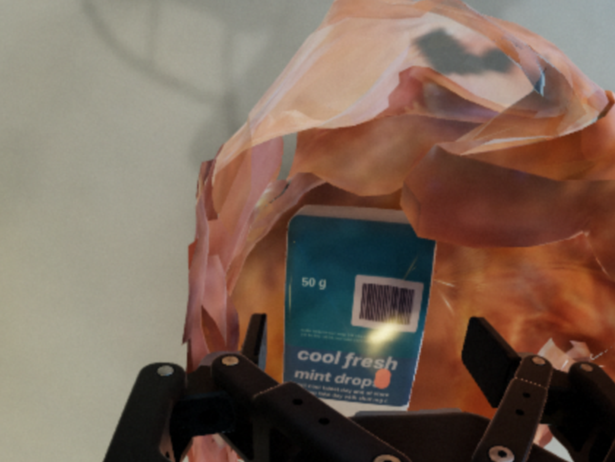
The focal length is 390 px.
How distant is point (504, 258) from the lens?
0.181 metres

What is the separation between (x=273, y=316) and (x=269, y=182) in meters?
0.088

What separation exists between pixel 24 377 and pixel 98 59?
21.4 cm

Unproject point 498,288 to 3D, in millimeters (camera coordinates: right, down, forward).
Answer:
(100, 28, 186)

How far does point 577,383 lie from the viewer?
10.0 cm

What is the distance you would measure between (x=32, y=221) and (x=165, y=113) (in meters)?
0.101

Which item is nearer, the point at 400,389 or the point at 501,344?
the point at 501,344

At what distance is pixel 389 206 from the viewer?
0.585ft

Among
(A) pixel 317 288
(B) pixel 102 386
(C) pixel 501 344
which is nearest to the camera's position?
(C) pixel 501 344

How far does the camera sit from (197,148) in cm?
17.4

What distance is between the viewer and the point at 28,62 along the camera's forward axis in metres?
0.162

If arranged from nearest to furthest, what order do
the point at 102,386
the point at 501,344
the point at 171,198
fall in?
the point at 501,344 → the point at 171,198 → the point at 102,386

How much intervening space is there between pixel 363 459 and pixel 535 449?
0.046 metres

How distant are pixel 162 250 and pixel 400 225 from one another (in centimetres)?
11.5

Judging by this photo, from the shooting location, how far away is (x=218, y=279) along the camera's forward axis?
0.424 feet

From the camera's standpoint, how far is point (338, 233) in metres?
0.152

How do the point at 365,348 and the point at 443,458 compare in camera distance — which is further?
the point at 365,348

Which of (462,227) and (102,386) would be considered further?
(102,386)

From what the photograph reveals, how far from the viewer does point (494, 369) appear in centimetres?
12.7

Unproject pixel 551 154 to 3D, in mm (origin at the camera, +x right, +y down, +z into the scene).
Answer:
(68, -23, 95)

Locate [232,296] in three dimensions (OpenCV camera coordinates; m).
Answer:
(-0.037, 0.032, 0.190)

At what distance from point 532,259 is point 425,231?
122 mm

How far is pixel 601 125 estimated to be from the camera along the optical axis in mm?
82
